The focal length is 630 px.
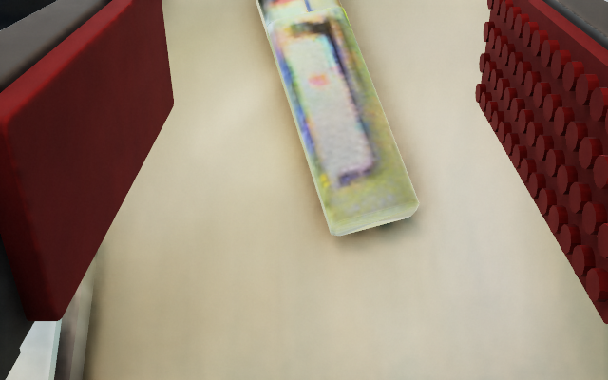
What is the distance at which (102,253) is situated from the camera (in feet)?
0.578

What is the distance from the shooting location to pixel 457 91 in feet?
0.654

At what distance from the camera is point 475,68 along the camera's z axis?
0.665 ft

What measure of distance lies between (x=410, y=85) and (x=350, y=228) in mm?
55

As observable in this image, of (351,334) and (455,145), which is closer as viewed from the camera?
(351,334)

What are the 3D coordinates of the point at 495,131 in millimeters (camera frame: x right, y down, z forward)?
(28, -9, 94)

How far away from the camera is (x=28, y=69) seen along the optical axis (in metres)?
0.061

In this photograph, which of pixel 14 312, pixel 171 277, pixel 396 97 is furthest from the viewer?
pixel 396 97

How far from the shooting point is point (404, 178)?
175 mm

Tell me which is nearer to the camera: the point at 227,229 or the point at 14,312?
the point at 14,312

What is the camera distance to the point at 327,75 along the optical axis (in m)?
0.187

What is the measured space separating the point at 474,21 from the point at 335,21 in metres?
0.050

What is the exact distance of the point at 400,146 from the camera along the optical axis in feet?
0.627

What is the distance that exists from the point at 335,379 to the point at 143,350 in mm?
51

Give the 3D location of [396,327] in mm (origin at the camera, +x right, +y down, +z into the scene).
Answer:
(25, 37, 169)

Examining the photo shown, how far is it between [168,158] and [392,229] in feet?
0.228

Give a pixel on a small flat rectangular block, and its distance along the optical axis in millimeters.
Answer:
[351,117], 182 millimeters

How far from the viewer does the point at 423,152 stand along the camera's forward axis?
19.1 centimetres
